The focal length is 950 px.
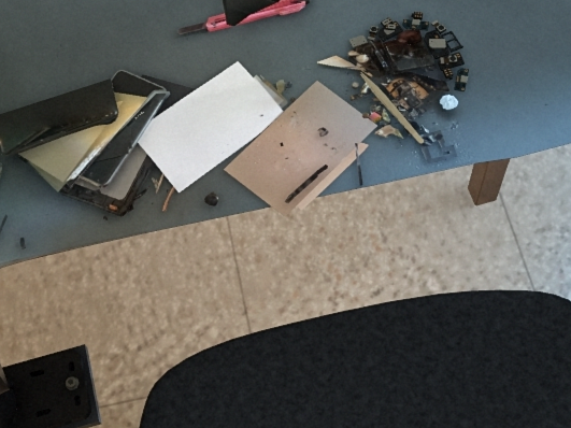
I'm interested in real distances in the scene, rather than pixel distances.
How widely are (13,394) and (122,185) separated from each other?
0.816 feet

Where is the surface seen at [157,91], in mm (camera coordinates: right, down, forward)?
(-145, -138, 1062)

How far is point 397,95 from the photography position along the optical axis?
3.478 feet

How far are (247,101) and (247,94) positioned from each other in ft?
0.033

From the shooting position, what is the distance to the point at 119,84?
1069 millimetres

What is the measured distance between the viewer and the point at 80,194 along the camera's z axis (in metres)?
1.023

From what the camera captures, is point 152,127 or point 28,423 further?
point 152,127

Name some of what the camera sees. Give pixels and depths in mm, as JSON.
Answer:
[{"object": "white sheet", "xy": [187, 147], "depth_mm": 1043}, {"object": "black phone housing", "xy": [84, 108], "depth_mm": 1047}, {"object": "pinkish-tan plate", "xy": [277, 175], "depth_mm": 1026}, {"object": "yellowish-tan sheet", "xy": [110, 132], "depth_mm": 1040}]

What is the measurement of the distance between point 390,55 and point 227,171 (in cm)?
23.0

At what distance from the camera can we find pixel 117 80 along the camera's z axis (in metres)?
1.072

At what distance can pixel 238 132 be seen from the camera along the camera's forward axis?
105.1 cm

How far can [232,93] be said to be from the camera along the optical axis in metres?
1.073

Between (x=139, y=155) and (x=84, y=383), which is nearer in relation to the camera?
(x=84, y=383)

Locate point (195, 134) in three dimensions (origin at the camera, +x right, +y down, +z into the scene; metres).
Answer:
(-0.101, -0.088, 1.049)

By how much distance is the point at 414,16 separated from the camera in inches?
43.38

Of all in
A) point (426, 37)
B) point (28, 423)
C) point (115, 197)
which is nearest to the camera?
point (28, 423)

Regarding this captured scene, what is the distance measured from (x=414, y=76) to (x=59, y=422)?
53.2 centimetres

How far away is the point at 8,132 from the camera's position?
1.038 metres
